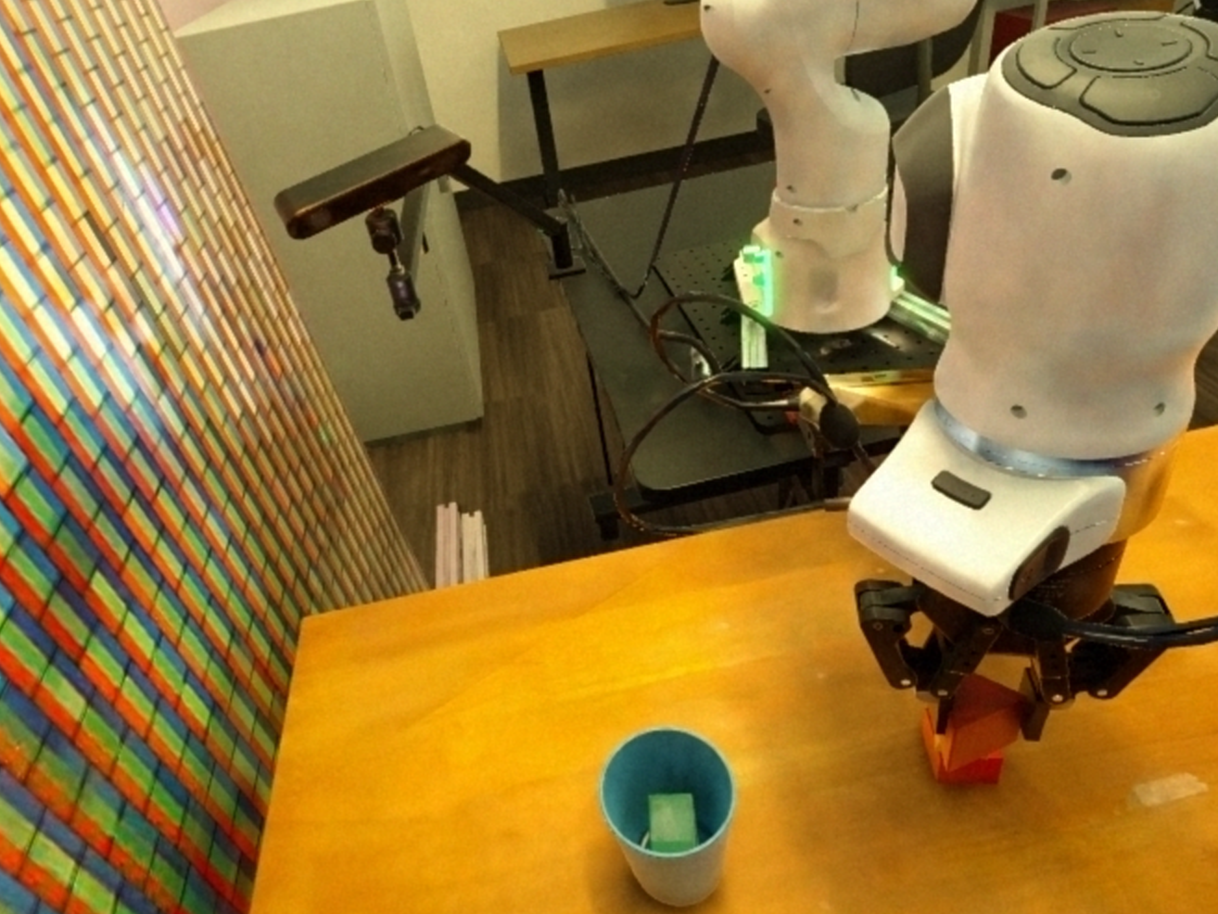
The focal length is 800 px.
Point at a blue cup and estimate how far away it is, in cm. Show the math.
Position in the image: (644, 762)
Opposite edges: (619, 843), (733, 782)
Span in pixels = sqrt((733 - 619)^2 + (843 - 782)^2) = 129 px
Physical span: about 7.4 cm
Depth = focal length * physical span / span in pixels = 800 * 7.4 / 129 = 45.9 cm
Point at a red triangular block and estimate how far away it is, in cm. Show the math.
Position in the image: (974, 722)
Opposite edges: (967, 763), (999, 682)
Span in pixels = sqrt((999 - 967)^2 + (763 - 682)^2) = 87 px
Physical span: about 5.0 cm
Depth = focal length * physical span / span in pixels = 800 * 5.0 / 87 = 46.0 cm
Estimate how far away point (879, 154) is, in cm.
80.0
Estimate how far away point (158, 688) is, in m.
0.597
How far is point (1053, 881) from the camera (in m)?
0.459
